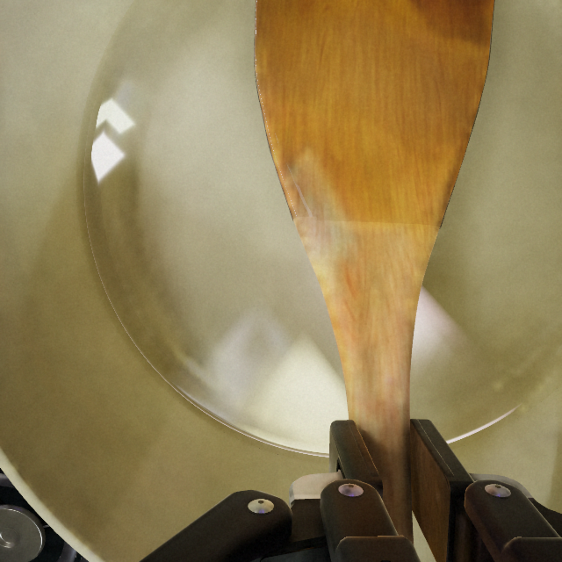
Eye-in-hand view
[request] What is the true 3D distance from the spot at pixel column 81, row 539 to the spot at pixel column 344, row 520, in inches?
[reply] Approx. 3.6 in
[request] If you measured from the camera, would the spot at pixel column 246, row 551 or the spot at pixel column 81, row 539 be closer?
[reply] The spot at pixel column 246, row 551
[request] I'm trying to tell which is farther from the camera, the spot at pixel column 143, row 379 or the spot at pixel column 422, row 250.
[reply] The spot at pixel column 143, row 379
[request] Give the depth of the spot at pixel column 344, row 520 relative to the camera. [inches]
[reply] Approx. 4.2 in
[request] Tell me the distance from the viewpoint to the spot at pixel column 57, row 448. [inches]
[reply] Approx. 6.9 in
